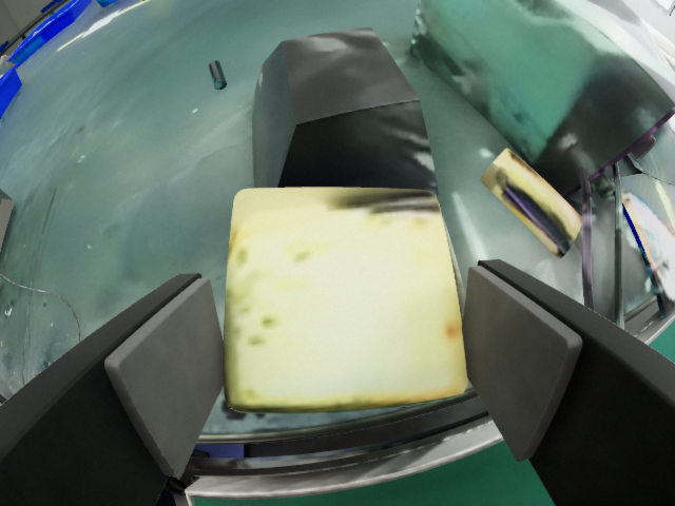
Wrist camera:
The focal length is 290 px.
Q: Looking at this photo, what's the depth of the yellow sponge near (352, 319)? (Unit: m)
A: 0.069 m or so.
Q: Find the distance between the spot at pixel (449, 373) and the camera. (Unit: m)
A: It's 0.063 m away.
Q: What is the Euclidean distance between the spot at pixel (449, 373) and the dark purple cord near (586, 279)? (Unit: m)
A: roughly 0.112 m
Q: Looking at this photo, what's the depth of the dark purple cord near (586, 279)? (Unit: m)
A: 0.112 m or so.
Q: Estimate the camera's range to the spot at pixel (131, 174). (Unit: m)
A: Roughly 0.163 m from the viewpoint.
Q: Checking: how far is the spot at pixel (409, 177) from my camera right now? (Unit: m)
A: About 0.119 m.
